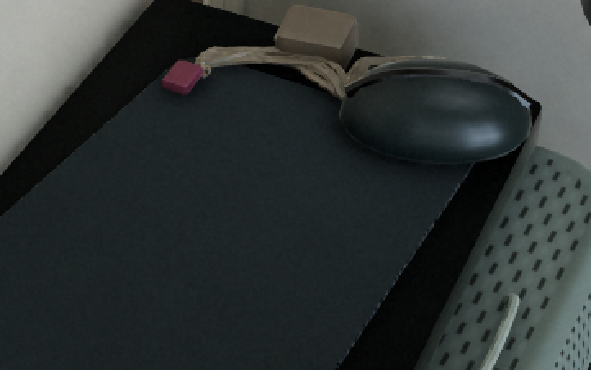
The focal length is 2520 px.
Estimate the distance between the camera and the beige charger at (324, 49).
About 1.33 m.
How far is the point at (53, 346) from where the picture was taken?
Around 1.17 m.
Give me the range from the camera to the computer mouse at (446, 103).
Around 1.27 m.
Please tell me the depth of the mouse mat at (213, 298) as seen from the camera.
The camera is 1.20 m from the mouse mat at (213, 298).
camera to the point at (377, 92) distance pls
Looks like 1.28 m.
how far the computer mouse at (446, 103) from the pink block at (182, 71)
Around 0.15 m.
How far does the pink block at (182, 71) lie from the point of view of this shot?
Approximately 1.32 m.
Distance of the point at (570, 202) from the lens?
I'd estimate 1.31 m.
